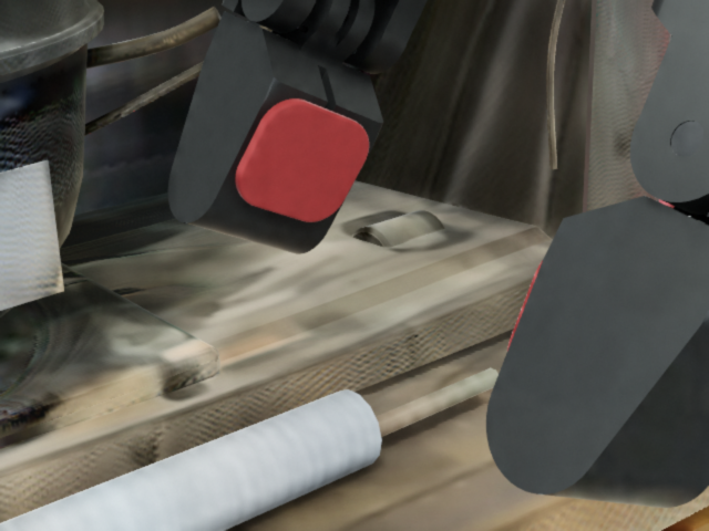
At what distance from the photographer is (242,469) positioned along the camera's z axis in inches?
11.34

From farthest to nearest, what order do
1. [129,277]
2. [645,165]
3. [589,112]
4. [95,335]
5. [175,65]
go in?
[175,65], [589,112], [129,277], [95,335], [645,165]

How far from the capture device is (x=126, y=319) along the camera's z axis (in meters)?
0.367

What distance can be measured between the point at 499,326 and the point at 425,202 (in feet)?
0.363

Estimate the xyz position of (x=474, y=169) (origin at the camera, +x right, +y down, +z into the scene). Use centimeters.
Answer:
(5.3, -4.2, 47.9)

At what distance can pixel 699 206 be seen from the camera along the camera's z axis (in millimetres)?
175

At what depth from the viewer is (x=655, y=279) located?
0.176 m

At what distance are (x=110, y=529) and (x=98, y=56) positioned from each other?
0.150 metres

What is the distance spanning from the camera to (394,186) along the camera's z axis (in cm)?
52.2

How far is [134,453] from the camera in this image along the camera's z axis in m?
0.313

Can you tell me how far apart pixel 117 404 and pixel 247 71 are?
0.111 m

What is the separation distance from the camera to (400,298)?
1.319 ft

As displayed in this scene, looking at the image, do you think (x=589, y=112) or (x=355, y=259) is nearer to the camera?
(x=355, y=259)

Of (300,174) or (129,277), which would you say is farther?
(129,277)

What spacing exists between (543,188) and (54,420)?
0.745ft

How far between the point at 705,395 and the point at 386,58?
0.144 m

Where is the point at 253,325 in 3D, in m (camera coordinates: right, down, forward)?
(-0.035, 0.021, 0.376)

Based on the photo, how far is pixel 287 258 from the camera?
0.441 meters

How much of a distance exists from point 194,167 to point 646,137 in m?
0.137

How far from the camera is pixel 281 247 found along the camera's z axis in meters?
0.299

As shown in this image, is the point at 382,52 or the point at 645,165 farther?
the point at 382,52

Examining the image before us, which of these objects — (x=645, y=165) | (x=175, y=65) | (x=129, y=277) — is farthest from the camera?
(x=175, y=65)

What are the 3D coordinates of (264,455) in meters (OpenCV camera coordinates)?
(-0.024, 0.051, 0.293)
